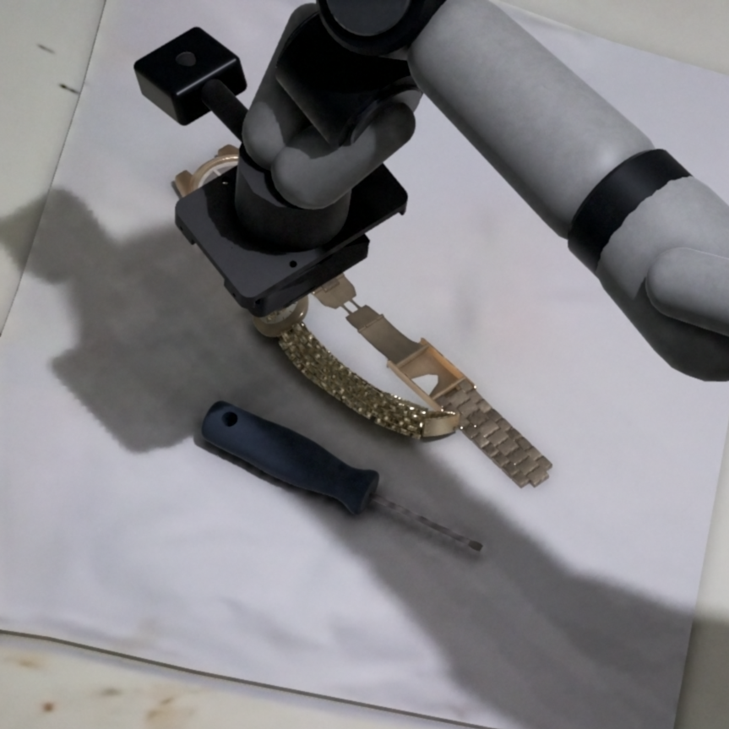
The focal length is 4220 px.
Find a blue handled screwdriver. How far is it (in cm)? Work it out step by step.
Location: (323, 466)
Edges: (205, 415), (480, 550)
Apparent size = sqrt((480 - 205)**2 + (550 - 415)**2) = 306 px
Physical size ~ 16.2 cm
Distance = focal length * physical size / apparent size = 4220 * 16.2 / 306 = 223.4 cm
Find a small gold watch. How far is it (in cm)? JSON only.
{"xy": [276, 323], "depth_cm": 226.7}
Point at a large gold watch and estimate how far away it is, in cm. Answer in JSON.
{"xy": [523, 464], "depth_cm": 224.1}
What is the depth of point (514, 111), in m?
1.93
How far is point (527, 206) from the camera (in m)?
2.36
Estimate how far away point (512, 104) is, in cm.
192.6
